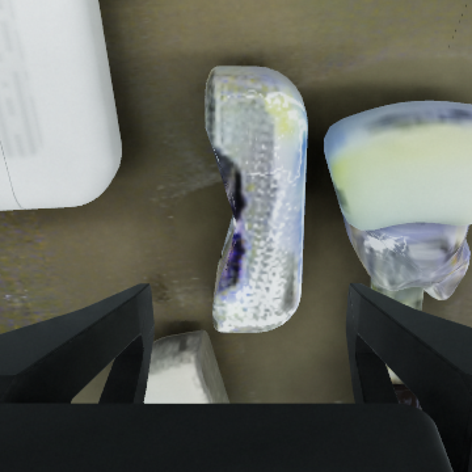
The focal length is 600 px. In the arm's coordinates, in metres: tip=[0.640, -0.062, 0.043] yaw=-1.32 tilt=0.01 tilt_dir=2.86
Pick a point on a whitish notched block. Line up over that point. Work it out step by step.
Whitish notched block: pixel (253, 121)
Going straight down, the gripper lands at: (252, 231)
Offset right in the image ≈ 0.000 m
Offset up in the image ≈ 0.035 m
Image right, in the arm's axes = (cos(yaw), sin(yaw)) = (cos(-1.32), sin(-1.32)) = (0.248, -0.969)
Image up, in the arm's axes = (-sin(yaw), cos(yaw)) = (0.969, 0.248)
Move = offset right × image right + offset up × image up = 0.000 × (0.248, -0.969) + 0.035 × (0.969, 0.248) = (0.034, 0.009) m
Goal = tip + move = (0.640, -0.062) + (0.034, 0.009) = (0.674, -0.053) m
Distance to move = √(0.034² + 0.009²) = 0.035 m
Lined up before moving (within 0.02 m)? 0.035 ≥ 0.02, so no
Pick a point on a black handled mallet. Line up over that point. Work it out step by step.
Black handled mallet: pixel (388, 155)
Going straight down, the gripper lands at: (252, 231)
Offset right in the image ≈ 0.040 m
Offset up in the image ≈ 0.026 m
Image right, in the arm's axes = (cos(yaw), sin(yaw)) = (cos(-1.32), sin(-1.32)) = (0.248, -0.969)
Image up, in the arm's axes = (-sin(yaw), cos(yaw)) = (0.969, 0.248)
Move = offset right × image right + offset up × image up = 0.040 × (0.248, -0.969) + 0.026 × (0.969, 0.248) = (0.035, -0.032) m
Goal = tip + move = (0.640, -0.062) + (0.035, -0.032) = (0.675, -0.094) m
Distance to move = √(0.035² + (-0.032)²) = 0.047 m
Lined up before moving (within 0.02 m)? 0.047 ≥ 0.02, so no
